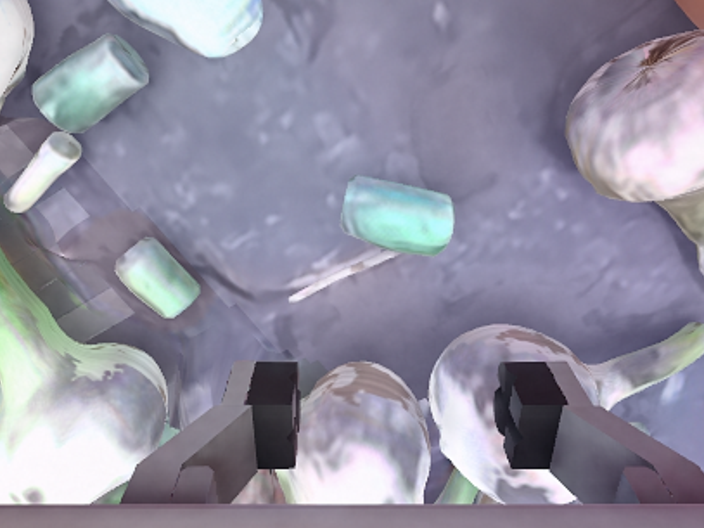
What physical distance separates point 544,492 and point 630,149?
10.4 centimetres

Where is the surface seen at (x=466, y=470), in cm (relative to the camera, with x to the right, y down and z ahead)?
(3.8, 6.9, 18.7)

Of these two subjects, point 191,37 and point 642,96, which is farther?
point 191,37

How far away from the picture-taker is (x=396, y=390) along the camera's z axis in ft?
0.60

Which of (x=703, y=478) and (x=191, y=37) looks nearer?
(x=703, y=478)

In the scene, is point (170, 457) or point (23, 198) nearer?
point (170, 457)

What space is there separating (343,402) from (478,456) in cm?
4.6

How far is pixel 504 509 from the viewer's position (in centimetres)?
8.0

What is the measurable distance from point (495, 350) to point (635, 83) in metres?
0.09

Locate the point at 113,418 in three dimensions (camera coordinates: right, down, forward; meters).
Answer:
(-0.077, 0.050, 0.179)

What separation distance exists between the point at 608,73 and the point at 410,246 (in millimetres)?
76

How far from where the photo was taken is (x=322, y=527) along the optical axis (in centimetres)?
7.6

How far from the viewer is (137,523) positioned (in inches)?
3.03

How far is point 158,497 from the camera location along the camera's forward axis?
90 mm

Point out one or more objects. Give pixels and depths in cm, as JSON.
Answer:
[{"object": "cut stalk", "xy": [99, 83], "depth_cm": 16.2}]

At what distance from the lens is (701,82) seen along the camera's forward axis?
134mm

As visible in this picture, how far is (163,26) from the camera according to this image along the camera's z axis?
0.550 ft

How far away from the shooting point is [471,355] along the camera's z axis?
0.18 metres
